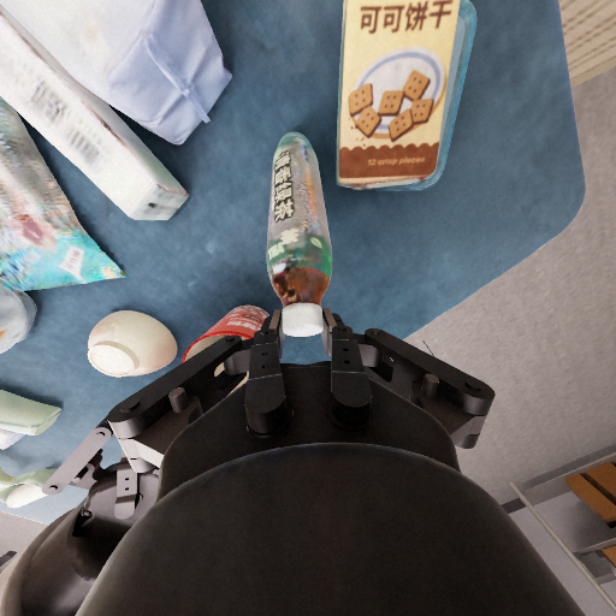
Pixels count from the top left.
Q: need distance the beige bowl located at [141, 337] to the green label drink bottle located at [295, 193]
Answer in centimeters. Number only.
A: 30.9
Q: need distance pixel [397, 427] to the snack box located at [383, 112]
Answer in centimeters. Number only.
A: 24.3
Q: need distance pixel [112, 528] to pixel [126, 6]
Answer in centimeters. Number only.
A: 37.7
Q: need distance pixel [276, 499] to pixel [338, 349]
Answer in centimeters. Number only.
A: 6.7
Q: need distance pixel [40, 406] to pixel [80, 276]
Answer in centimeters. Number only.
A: 30.3
